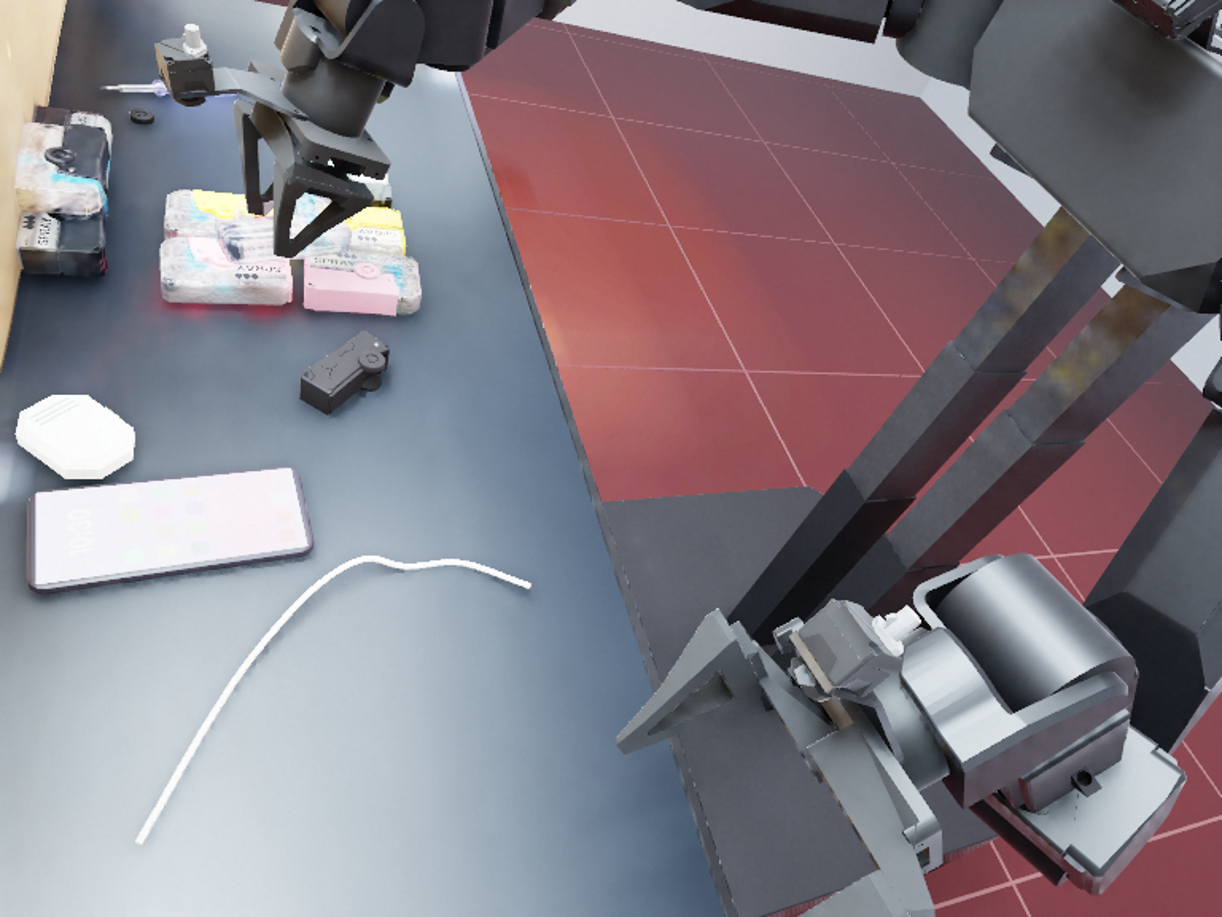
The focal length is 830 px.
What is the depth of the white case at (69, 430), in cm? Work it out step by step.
True span: about 6.5 cm
Edge pixels: (33, 404), (120, 467)
Apparent span = sqrt((120 - 33)^2 + (467 - 404)^2) = 107 px
Distance = focal length * true span / apparent span = 830 * 6.5 / 107 = 50.4 cm
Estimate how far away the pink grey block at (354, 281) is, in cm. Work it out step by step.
True span: about 9.1 cm
Edge pixels: (304, 278), (419, 286)
Apparent span = sqrt((419 - 304)^2 + (286 - 278)^2) = 115 px
Distance = focal length * true span / apparent span = 830 * 9.1 / 115 = 65.7 cm
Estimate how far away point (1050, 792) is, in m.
0.46
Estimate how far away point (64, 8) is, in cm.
84.3
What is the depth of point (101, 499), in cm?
50.1
